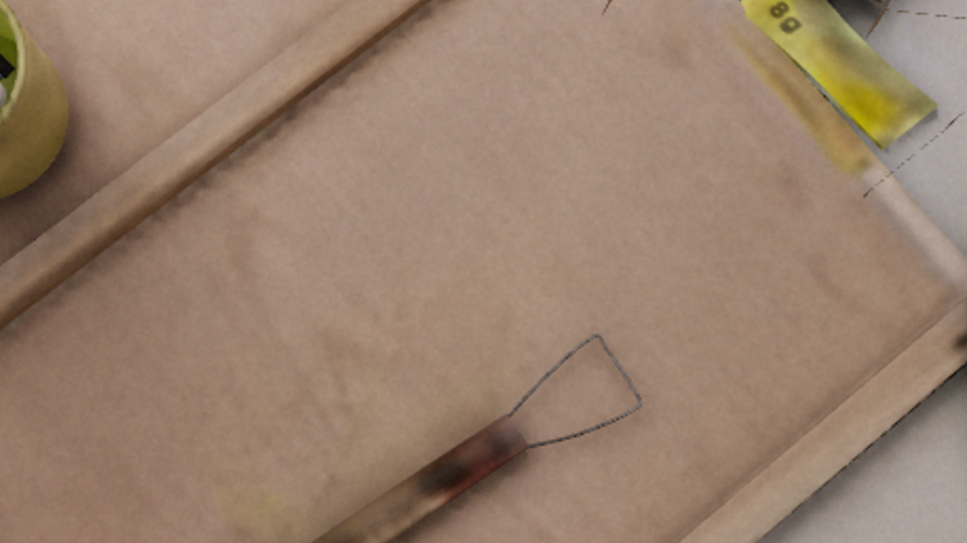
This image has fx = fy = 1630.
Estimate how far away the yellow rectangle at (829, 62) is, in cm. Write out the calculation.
Actual size ~ 3.0 cm
Edges: (811, 82), (856, 35)
Apparent size = sqrt((856 - 811)**2 + (82 - 35)**2) = 65 px
Depth = focal length * actual size / apparent size = 1630 * 3.0 / 65 = 75.2 cm
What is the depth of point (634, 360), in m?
0.701
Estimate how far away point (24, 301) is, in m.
0.692
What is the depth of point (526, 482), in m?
0.690
